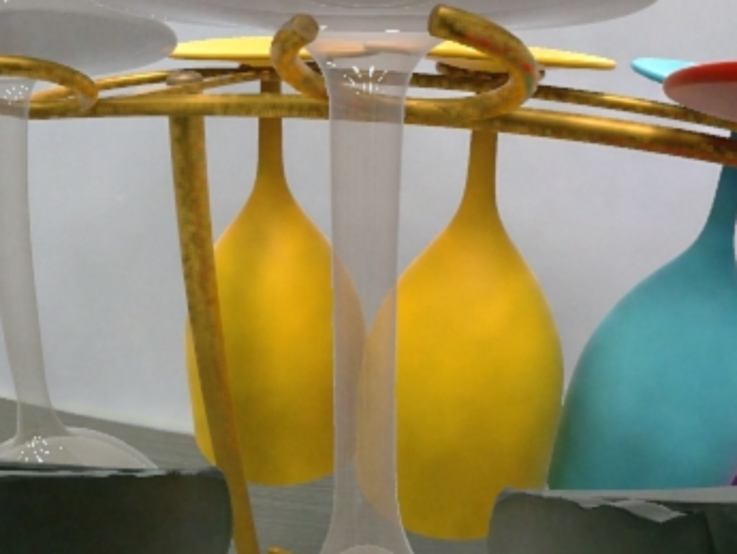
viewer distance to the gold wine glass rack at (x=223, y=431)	18.3 cm
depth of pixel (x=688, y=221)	42.8 cm
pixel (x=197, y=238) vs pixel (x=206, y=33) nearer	pixel (x=197, y=238)
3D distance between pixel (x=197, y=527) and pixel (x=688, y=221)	47.3 cm
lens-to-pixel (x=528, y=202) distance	44.2 cm
